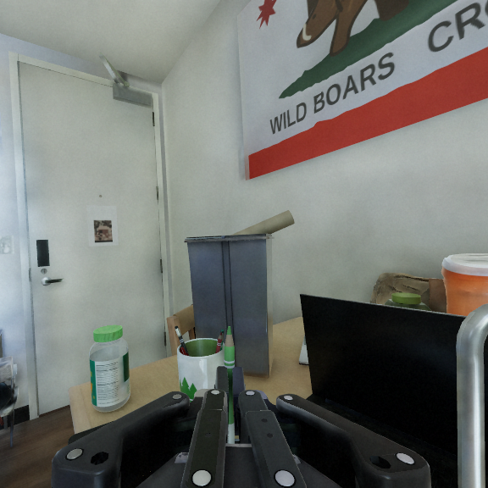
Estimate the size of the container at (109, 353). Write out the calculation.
Actual size ~ 13.8 cm
Edge pixels: (108, 342), (111, 410)
Size in the image = sqrt((111 - 108)**2 + (410 - 342)**2) = 68 px
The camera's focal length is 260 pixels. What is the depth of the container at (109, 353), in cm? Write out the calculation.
Distance = focal length * actual size / size in the image = 260 * 13.8 / 68 = 52.8 cm
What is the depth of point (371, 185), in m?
0.882
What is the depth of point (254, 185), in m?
1.365
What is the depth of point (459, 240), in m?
0.701
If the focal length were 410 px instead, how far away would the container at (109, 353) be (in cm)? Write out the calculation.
Distance = focal length * actual size / size in the image = 410 * 13.8 / 68 = 83.2 cm
